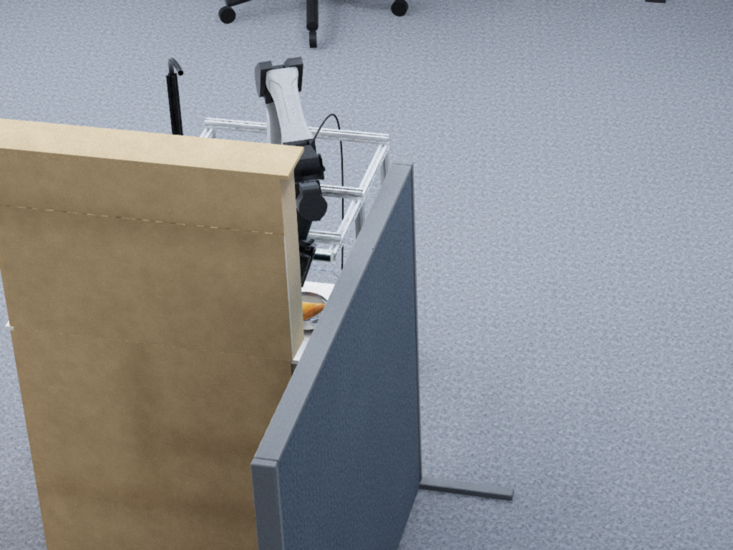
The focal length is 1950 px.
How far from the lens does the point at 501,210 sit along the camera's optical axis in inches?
220.11

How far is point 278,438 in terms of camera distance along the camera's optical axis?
3338 millimetres

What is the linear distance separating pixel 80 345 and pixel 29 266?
20.4 cm

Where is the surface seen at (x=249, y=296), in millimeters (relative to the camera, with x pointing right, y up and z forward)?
(-232, -43, 3862)

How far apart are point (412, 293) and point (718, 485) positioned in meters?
0.90

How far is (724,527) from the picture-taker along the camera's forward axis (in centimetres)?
441.9

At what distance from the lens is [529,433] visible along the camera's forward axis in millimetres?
4729

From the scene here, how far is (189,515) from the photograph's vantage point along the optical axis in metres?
4.23

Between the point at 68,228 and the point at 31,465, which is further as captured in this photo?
the point at 31,465

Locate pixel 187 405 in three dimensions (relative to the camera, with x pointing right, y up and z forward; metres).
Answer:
(-0.373, -0.272, 4.060)

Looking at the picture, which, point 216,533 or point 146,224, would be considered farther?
point 216,533

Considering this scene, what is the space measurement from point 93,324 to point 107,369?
115 mm

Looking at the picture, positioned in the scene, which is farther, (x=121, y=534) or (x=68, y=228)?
(x=121, y=534)

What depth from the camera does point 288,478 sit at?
11.068ft

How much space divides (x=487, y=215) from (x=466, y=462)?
3.658 feet

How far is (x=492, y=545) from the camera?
173.12 inches

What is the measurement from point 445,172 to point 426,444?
1.29 metres

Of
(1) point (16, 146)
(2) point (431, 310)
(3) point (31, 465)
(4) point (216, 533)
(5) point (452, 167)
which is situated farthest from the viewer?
(5) point (452, 167)

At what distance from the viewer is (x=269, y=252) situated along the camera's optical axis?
379.1 centimetres

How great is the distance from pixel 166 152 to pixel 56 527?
1031 millimetres

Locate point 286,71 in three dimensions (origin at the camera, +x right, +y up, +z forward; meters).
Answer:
(-0.165, 0.420, 4.028)

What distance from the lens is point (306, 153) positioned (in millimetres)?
3940

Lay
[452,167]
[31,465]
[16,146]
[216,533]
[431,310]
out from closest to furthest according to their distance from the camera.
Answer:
[16,146], [216,533], [31,465], [431,310], [452,167]
